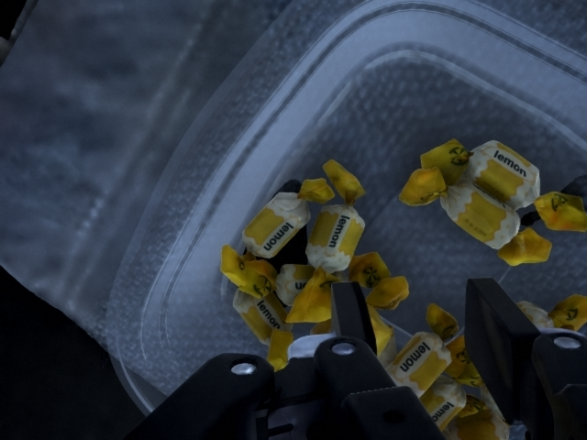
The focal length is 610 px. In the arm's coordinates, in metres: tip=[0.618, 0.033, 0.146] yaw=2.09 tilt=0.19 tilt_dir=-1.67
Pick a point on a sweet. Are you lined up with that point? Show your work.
Sweet: pixel (523, 245)
Spot straight below the gripper: (402, 260)
Error right in the image ~ 0.040 m
Error up in the image ~ 0.007 m
Image right, in the arm's axes = (cos(yaw), sin(yaw)) = (cos(2.09), sin(2.09)) = (-0.496, 0.868)
Image up, in the arm's axes = (-sin(yaw), cos(yaw)) = (-0.868, -0.496)
Move = error right * image right + error up * image up = 0.040 * (-0.496, 0.868) + 0.007 * (-0.868, -0.496) = (-0.026, 0.031) m
New position = tip + move = (0.618, 0.033) + (-0.026, 0.031) = (0.592, 0.064) m
Length of the move = sqrt((-0.026)**2 + 0.031**2) = 0.040 m
Lined up (within 0.02 m)? 0.040 >= 0.02, so no
